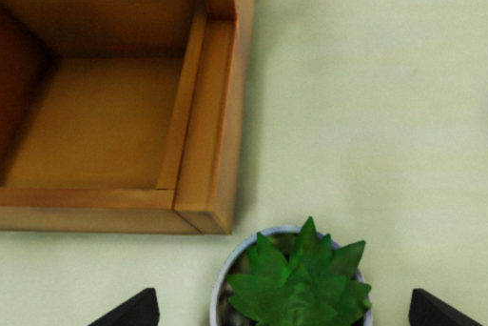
**Question:** How far above or below the gripper's pointing line is pixel 124,163 in the wrist camera image?
A) 25 millimeters up
B) 25 millimeters down
**Answer:** A

**Question:** Pixel 213,142: how far above or below the gripper axis, as the wrist camera sees it?
A) 49 millimeters up
B) 49 millimeters down
**Answer:** A

**Question:** Please estimate how far pixel 213,142 lies ahead of the gripper tips along its pointing axis.
A) 8 millimeters
B) 75 millimeters
C) 17 millimeters
D) 36 millimeters
**Answer:** D

**Question:** What forward advance puts the fingertips level with pixel 124,163?
A) 147 millimeters
B) 75 millimeters
**Answer:** B

**Question:** I need to center on pixel 213,142. Shift left or right?
A) left
B) right
**Answer:** A

